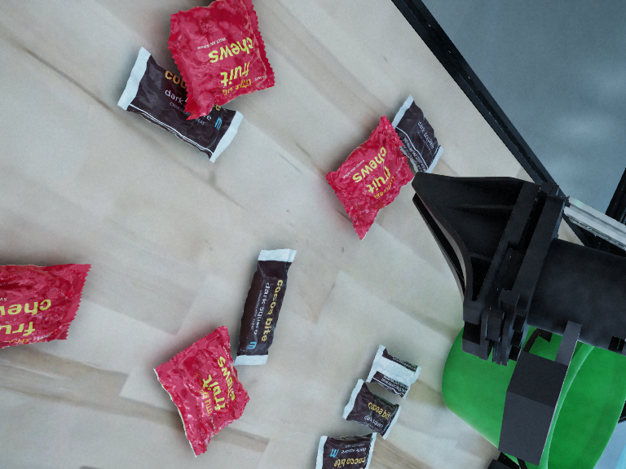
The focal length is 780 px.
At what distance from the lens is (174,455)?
0.511 meters

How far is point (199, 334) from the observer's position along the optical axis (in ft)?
1.632

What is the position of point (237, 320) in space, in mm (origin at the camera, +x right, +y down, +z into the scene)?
(-50, 57, 520)

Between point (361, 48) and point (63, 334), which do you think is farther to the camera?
point (361, 48)

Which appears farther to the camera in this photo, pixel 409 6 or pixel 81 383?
pixel 409 6

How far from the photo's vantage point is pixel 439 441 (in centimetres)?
78.3

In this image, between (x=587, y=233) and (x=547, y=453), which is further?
(x=587, y=233)

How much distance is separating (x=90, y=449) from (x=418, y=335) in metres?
0.329

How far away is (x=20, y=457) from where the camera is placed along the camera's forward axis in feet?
1.392

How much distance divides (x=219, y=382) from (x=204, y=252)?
85 millimetres

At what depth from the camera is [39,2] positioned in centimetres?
36.3

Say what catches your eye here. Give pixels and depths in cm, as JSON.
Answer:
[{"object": "red candy bag", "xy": [215, 33], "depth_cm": 41.7}, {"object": "dark candy bar", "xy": [213, 134], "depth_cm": 44.7}]

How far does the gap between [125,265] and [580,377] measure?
523 mm

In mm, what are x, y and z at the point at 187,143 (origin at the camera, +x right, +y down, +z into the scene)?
(-72, -52, 449)

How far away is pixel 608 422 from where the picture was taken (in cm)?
76.8

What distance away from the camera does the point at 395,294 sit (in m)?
0.651

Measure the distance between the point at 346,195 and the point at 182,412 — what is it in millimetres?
184

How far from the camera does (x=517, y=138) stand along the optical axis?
729mm
